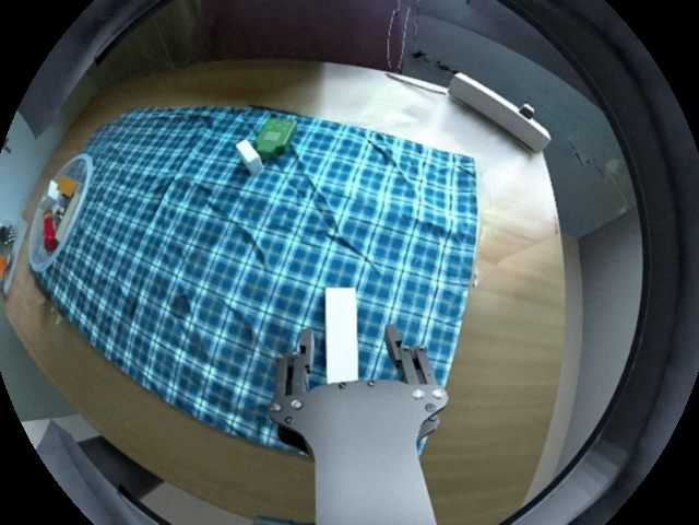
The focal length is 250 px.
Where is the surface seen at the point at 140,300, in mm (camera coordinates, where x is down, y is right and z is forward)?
(44, -244, 220)

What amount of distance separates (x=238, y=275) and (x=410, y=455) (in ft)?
0.721

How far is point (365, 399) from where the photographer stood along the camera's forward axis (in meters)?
0.111

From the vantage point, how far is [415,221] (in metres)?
0.267

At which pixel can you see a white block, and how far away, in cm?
(336, 321), 22.1 cm

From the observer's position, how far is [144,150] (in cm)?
28.5

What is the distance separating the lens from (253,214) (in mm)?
259

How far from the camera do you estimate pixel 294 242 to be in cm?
25.3

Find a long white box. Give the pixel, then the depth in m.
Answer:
(519, 128), 0.317 m

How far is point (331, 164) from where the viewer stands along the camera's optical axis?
284mm

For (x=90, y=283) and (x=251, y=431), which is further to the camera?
(x=90, y=283)

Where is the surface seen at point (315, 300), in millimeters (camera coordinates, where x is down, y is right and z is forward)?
(36, -33, 236)

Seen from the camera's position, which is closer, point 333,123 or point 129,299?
point 129,299

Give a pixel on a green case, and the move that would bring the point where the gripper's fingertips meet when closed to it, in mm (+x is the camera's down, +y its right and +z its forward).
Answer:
(279, 137), offset (-207, -86, 98)

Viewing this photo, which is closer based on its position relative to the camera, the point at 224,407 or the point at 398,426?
the point at 398,426

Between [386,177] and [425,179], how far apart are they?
0.049m

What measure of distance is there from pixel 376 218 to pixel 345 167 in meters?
0.075

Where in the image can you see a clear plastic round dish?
(83,162)

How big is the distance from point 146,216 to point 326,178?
0.242 meters

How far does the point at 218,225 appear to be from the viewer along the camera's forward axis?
9.95 inches

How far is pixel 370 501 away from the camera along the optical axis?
62 millimetres
